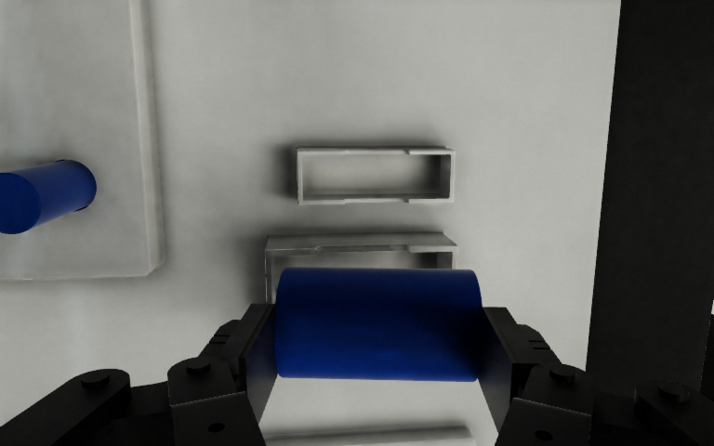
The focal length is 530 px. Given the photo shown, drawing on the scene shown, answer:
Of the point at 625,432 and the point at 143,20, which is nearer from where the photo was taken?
the point at 625,432

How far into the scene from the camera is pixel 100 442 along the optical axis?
99mm

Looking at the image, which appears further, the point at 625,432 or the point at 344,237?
the point at 344,237

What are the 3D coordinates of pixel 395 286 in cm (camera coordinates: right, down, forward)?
(1.1, 1.8, 15.0)

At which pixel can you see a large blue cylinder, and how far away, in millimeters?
(422, 323), 144 millimeters

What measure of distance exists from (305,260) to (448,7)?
0.340 feet

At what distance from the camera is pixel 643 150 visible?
20.9cm

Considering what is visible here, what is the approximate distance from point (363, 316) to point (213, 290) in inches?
2.94

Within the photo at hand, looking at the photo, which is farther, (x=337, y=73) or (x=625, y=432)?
(x=337, y=73)

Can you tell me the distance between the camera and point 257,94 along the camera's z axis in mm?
183

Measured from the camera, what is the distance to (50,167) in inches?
5.99

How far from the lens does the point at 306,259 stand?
7.74 inches

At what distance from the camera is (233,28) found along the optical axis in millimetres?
178

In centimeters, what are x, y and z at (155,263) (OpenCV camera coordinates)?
(-7.0, 1.4, 18.3)

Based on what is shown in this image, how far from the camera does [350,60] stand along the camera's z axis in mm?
184

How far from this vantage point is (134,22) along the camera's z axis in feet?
0.540

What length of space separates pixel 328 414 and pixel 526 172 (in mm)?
123
